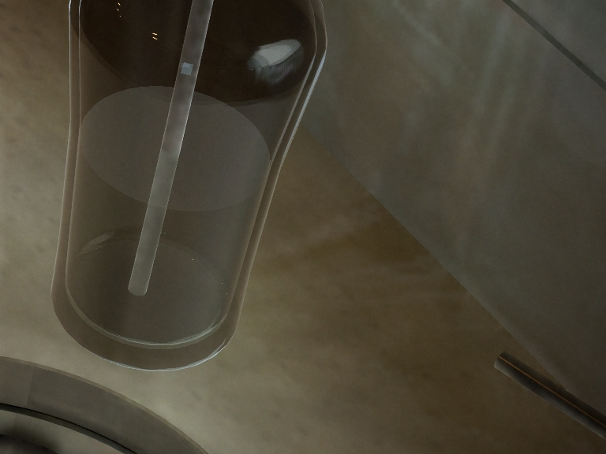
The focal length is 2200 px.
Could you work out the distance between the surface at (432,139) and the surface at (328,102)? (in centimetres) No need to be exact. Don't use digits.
Six centimetres
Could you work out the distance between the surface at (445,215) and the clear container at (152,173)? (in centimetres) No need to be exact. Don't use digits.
Fifteen centimetres
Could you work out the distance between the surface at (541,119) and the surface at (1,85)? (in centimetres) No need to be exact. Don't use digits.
Twenty centimetres
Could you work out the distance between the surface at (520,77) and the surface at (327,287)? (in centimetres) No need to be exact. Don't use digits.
Ten centimetres
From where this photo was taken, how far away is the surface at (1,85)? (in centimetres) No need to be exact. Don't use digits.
Seventy-eight centimetres
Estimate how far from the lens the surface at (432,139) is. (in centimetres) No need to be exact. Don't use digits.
Seventy-four centimetres
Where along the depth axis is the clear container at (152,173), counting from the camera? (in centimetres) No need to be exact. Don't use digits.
Sixty-three centimetres
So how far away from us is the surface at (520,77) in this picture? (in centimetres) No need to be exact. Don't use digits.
Seventy centimetres
